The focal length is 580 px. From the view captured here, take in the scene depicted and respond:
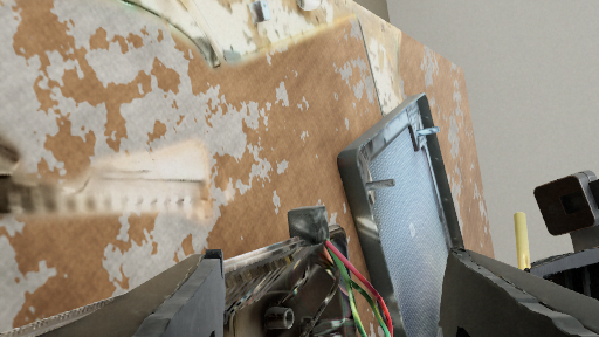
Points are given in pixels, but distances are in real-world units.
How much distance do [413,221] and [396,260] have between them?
3.26 inches

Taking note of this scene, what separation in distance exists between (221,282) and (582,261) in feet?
1.187

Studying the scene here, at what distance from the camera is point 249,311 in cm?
35.7

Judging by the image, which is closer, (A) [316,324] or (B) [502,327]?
(B) [502,327]

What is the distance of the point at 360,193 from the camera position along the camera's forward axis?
20.67 inches

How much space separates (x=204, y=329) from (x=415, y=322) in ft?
1.925

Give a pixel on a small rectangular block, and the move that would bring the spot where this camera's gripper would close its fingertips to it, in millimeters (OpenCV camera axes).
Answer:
(260, 6), offset (-35, -141, 337)

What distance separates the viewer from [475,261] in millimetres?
87

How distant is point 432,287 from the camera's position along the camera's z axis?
697mm

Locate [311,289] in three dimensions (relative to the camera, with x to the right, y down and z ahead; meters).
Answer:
(0.008, 0.080, 0.384)

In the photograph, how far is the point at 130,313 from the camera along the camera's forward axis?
6.3 centimetres

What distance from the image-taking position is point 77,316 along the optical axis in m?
0.199

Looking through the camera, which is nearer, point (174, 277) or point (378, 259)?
point (174, 277)

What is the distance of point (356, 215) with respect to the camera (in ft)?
1.752

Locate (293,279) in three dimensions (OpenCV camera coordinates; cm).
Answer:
(-0.4, 7.2, 37.9)

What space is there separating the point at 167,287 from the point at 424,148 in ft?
2.298

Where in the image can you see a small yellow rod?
(520, 248)

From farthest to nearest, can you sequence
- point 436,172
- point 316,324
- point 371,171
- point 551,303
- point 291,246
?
point 436,172 → point 371,171 → point 316,324 → point 291,246 → point 551,303

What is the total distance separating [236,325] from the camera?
0.343 meters
